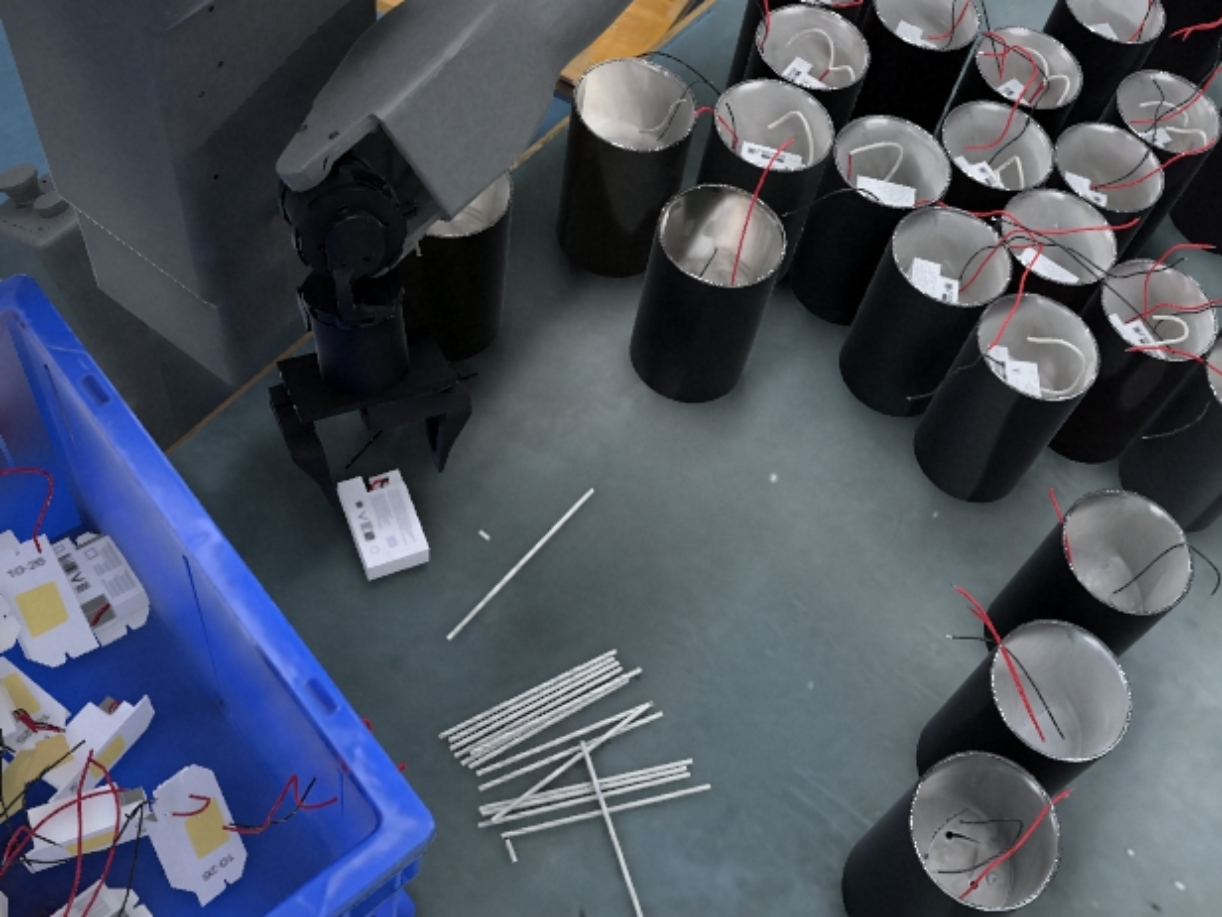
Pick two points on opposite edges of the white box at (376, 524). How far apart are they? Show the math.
Actual span ≈ 4.6 cm
Opposite edges: (351, 533), (414, 511)
Span in pixels = sqrt((414 - 351)^2 + (533 - 511)^2) = 67 px
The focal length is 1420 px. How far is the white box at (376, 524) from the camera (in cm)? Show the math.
Depth = focal length * actual span / span in pixels = 1420 * 4.6 / 67 = 97.5 cm
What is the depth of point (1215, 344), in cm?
107.0
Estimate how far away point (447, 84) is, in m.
0.847
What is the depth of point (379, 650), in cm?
97.8
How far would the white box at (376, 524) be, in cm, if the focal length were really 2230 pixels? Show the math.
Depth = focal length * actual span / span in pixels = 2230 * 4.6 / 67 = 153.1 cm
